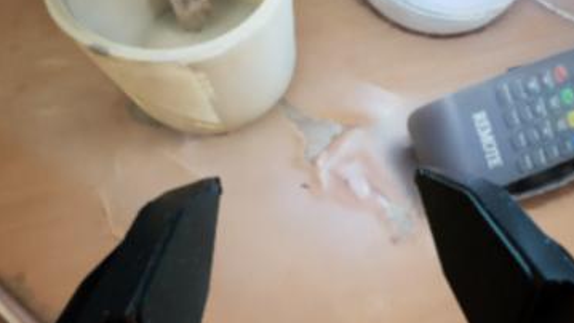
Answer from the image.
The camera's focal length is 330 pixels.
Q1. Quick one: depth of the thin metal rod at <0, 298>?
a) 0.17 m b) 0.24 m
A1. a) 0.17 m

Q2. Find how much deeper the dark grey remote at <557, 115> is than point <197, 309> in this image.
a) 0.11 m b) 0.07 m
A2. b) 0.07 m

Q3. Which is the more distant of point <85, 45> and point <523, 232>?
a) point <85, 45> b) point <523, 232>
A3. a) point <85, 45>

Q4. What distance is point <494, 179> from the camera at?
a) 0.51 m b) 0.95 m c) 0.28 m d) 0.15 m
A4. d) 0.15 m

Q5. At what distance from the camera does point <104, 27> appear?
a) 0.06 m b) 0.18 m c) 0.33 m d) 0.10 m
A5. b) 0.18 m

